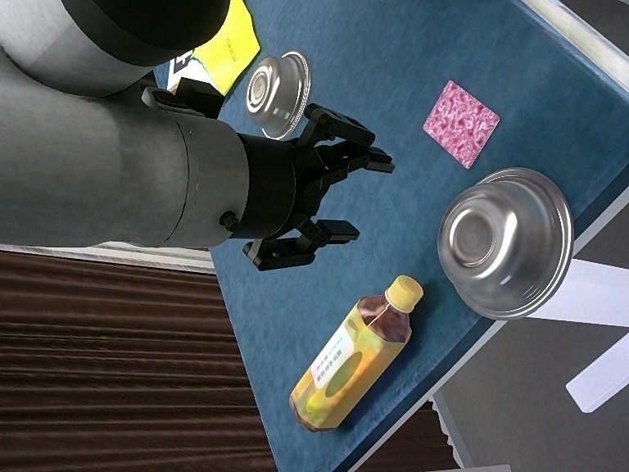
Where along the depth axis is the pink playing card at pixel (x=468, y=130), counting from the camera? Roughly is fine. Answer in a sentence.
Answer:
The image puts the pink playing card at pixel (x=468, y=130) at a depth of 0.61 m.
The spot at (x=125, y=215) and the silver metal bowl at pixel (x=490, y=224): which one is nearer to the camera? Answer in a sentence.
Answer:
Between the spot at (x=125, y=215) and the silver metal bowl at pixel (x=490, y=224), the one that comes first in depth is the spot at (x=125, y=215).
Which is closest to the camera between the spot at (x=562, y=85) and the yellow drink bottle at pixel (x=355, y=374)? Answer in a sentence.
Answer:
Weighing the spot at (x=562, y=85) against the yellow drink bottle at pixel (x=355, y=374) for camera distance, the nearer is the spot at (x=562, y=85).
